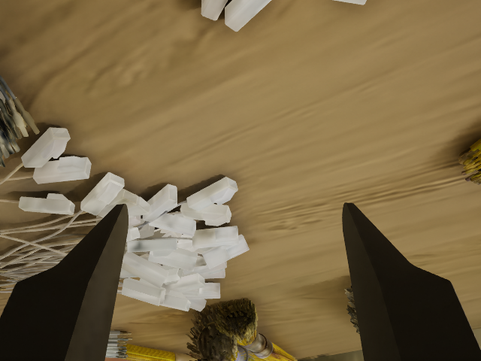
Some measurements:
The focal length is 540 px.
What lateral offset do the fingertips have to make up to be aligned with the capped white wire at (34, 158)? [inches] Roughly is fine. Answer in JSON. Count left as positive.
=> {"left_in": 4}
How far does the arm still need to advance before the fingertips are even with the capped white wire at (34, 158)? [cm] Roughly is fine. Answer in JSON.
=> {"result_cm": 11}
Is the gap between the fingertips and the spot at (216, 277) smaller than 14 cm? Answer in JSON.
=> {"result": false}
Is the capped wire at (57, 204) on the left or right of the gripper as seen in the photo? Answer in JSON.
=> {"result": "left"}
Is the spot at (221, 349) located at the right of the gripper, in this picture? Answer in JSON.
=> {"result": false}
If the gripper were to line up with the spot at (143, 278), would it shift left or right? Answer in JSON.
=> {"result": "left"}
